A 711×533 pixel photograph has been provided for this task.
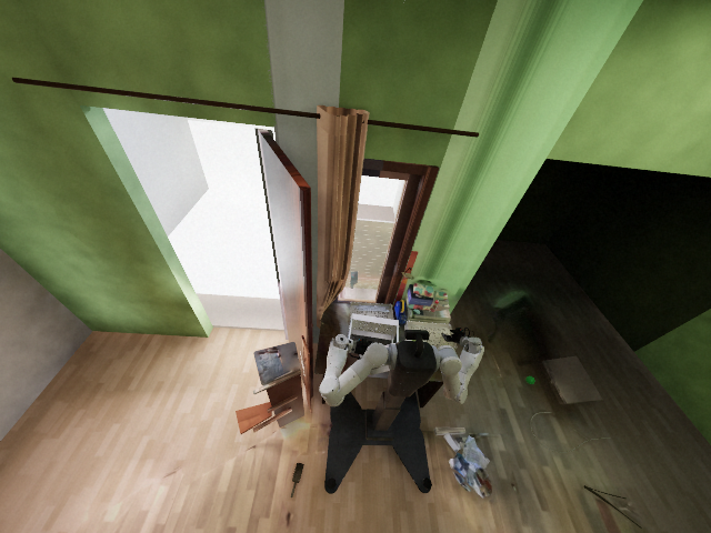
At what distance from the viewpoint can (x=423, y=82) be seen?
1.127m

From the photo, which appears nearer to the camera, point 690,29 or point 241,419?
point 690,29

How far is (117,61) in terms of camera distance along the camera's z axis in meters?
1.080

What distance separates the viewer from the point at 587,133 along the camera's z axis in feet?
4.164

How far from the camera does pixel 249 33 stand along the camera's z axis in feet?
3.342

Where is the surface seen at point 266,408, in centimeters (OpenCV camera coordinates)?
(-61.3, 97.1, 177.1)

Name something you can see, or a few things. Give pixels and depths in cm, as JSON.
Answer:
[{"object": "crumpled paper", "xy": [471, 461], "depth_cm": 202.6}, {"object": "white shelf", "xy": [390, 334], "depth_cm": 200.6}, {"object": "beige curtain", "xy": [337, 231], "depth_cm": 148.4}, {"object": "furniture", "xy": [280, 361], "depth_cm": 158.3}]

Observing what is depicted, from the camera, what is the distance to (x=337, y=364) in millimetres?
1380

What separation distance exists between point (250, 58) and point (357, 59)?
0.442 m

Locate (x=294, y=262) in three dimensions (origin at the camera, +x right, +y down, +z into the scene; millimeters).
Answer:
(-308, -20, 1312)

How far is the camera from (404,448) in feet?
6.773

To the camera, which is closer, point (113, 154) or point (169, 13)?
point (169, 13)

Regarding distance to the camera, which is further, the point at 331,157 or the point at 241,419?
the point at 241,419

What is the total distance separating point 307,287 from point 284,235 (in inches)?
12.18

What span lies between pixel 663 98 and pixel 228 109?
78.04 inches

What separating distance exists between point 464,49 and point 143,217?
1.961 m

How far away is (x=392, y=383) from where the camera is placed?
143.5 cm

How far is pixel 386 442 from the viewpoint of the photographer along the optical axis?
2076 mm
